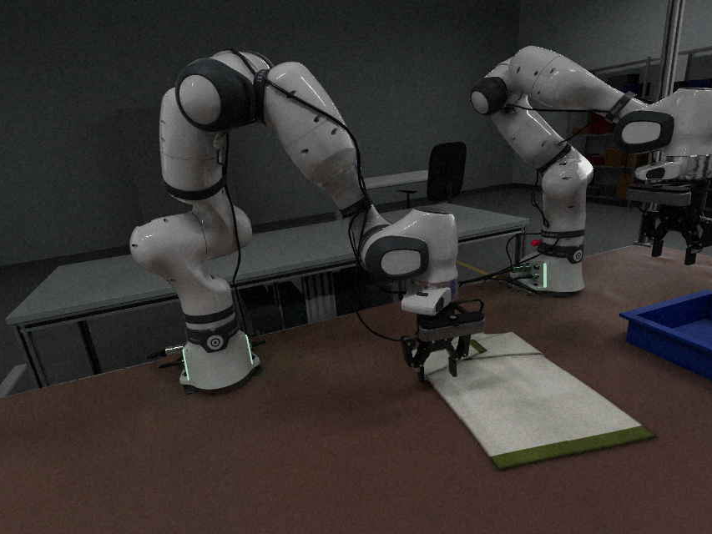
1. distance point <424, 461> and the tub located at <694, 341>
61.5 cm
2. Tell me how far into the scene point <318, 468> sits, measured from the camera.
67.8 cm
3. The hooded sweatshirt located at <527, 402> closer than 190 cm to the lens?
Yes
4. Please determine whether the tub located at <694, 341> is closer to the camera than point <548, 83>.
Yes
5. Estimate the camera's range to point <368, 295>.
206.3 cm
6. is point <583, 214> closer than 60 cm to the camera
No
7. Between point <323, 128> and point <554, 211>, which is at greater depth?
Point <554, 211>
